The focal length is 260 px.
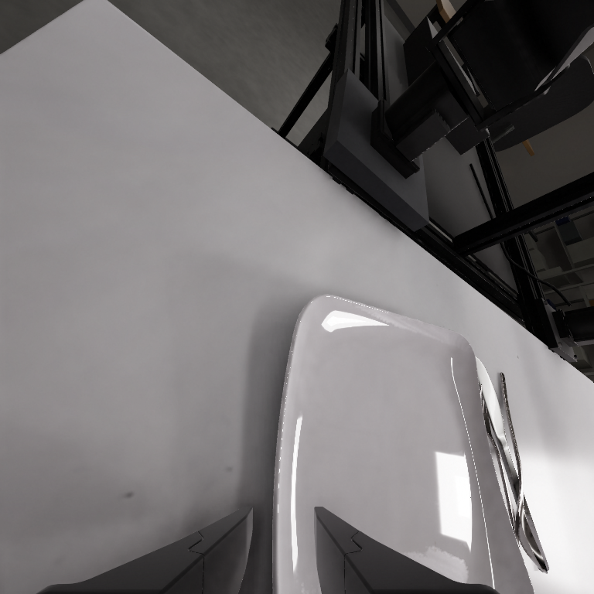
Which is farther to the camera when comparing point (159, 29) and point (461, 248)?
point (159, 29)

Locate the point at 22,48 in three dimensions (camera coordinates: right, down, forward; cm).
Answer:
(-14.2, -12.9, 13.5)

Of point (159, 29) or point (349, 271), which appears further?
point (159, 29)

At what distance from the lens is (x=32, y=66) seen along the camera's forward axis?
0.135 meters

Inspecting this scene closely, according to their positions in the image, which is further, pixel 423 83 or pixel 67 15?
pixel 423 83

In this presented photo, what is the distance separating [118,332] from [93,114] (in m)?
0.125

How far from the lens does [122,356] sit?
0.119 m

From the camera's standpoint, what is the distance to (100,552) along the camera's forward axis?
9.7 centimetres

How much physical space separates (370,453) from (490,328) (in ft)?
1.066

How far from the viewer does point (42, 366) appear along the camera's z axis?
0.103 m

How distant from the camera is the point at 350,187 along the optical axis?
10.57 inches

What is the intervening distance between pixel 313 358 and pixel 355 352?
1.75 inches

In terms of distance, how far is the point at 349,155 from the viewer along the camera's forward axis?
0.780ft

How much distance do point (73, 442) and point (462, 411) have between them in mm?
299

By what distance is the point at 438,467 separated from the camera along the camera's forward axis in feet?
0.696

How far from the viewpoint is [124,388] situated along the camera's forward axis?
116 millimetres

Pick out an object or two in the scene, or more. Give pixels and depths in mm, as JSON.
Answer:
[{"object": "silver spoon", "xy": [525, 543], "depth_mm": 231}]

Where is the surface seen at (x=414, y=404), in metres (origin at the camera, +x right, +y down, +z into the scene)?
(0.099, 0.091, 0.219)
